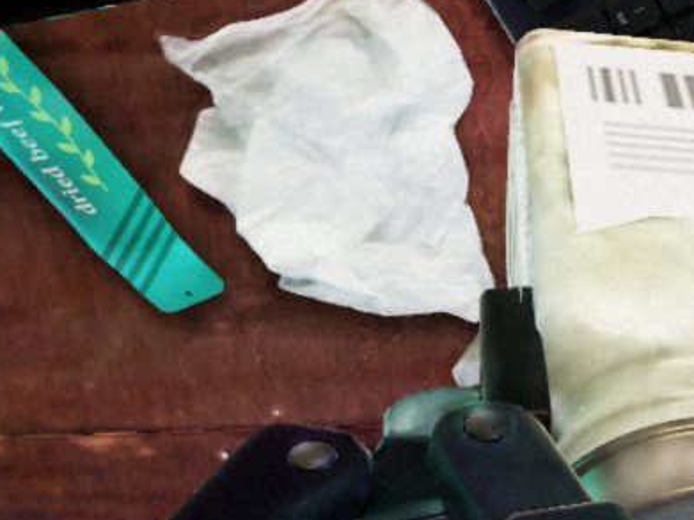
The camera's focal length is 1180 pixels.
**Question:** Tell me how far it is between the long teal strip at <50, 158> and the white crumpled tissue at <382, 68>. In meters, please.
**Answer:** About 0.137 m apart.

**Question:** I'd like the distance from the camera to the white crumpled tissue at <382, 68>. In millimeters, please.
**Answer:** I'd say 449 mm.

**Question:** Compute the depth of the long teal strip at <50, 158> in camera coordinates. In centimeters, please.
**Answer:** The long teal strip at <50, 158> sits about 47.5 cm away.

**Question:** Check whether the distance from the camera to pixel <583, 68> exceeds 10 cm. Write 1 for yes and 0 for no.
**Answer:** 1

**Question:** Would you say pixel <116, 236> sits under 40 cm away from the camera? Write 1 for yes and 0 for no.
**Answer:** 0

